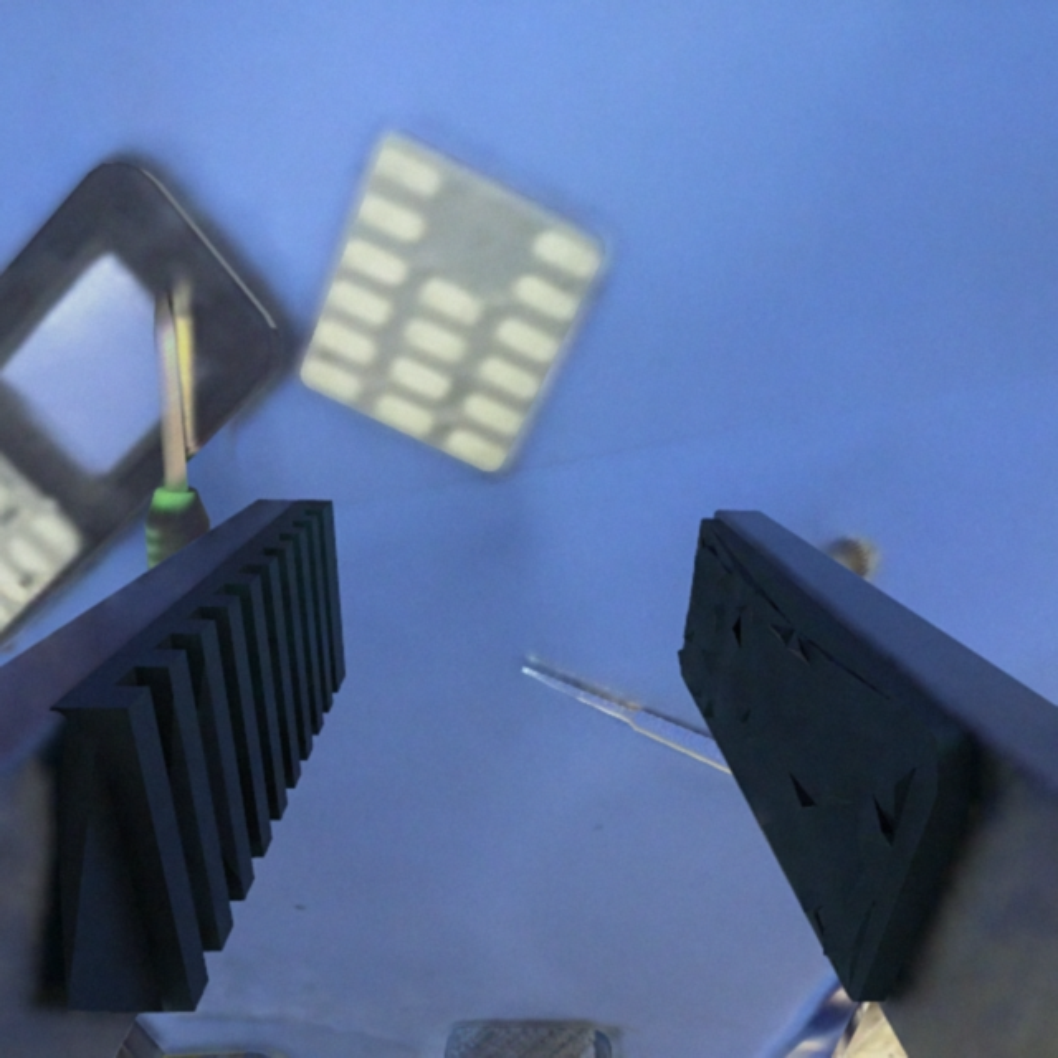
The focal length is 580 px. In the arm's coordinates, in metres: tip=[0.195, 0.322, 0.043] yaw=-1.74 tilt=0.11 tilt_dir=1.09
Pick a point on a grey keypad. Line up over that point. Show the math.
Grey keypad: at (448, 367)
Spot straight below the gripper: (532, 501)
Offset right in the picture ≈ -0.017 m
Offset up in the picture ≈ 0.026 m
Picture right, in the arm's axes = (cos(yaw), sin(yaw)) = (cos(-1.74), sin(-1.74)) = (-0.168, -0.986)
Picture up, in the arm's axes = (-sin(yaw), cos(yaw)) = (0.986, -0.168)
Move = offset right · picture right + offset up · picture up = -0.017 · (-0.168, -0.986) + 0.026 · (0.986, -0.168) = (0.028, 0.012) m
Goal = tip + move = (0.195, 0.322) + (0.028, 0.012) = (0.223, 0.334) m
Length of the move = √(0.028² + 0.012²) = 0.030 m
Lined up to begin with (within 0.02 m)? 0.030 ≥ 0.02, so no
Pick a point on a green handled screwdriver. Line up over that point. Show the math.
Green handled screwdriver: at (184, 508)
Spot straight below the gripper: (532, 501)
Offset right in the picture ≈ -0.067 m
Offset up in the picture ≈ -0.002 m
Picture right, in the arm's axes = (cos(yaw), sin(yaw)) = (cos(-1.74), sin(-1.74)) = (-0.168, -0.986)
Picture up, in the arm's axes = (-sin(yaw), cos(yaw)) = (0.986, -0.168)
Move = offset right · picture right + offset up · picture up = -0.067 · (-0.168, -0.986) + (-0.002) · (0.986, -0.168) = (0.009, 0.066) m
Goal = tip + move = (0.195, 0.322) + (0.009, 0.066) = (0.204, 0.388) m
Length of the move = √(0.009² + 0.066²) = 0.067 m
Lined up to begin with (within 0.02 m)? 0.067 ≥ 0.02, so no
